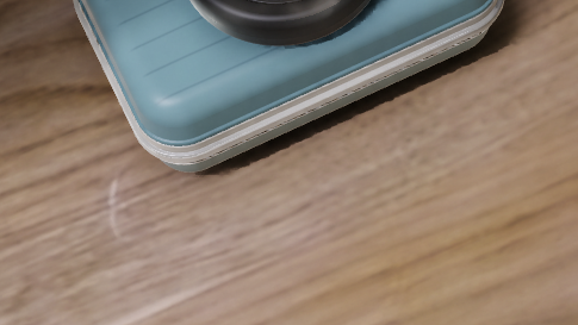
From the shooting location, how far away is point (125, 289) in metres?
0.544

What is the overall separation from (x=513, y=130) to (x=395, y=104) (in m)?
0.038

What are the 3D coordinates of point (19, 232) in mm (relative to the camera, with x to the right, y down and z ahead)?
(-83, 22, 555)

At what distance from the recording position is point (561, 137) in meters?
0.554

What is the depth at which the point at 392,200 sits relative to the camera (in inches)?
21.63

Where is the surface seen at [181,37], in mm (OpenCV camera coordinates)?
(-31, -36, 524)

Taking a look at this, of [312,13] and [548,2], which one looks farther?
[548,2]

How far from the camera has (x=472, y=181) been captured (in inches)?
21.65

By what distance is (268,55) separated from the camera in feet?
1.705

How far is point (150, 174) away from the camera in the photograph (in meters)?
0.559

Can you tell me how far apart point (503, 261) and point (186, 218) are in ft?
0.320

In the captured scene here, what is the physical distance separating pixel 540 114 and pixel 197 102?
11.2 cm

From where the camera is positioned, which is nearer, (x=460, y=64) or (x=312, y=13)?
(x=312, y=13)

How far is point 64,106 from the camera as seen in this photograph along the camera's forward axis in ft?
1.875

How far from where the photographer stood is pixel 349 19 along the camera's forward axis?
51.6 centimetres

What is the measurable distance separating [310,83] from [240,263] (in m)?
0.060
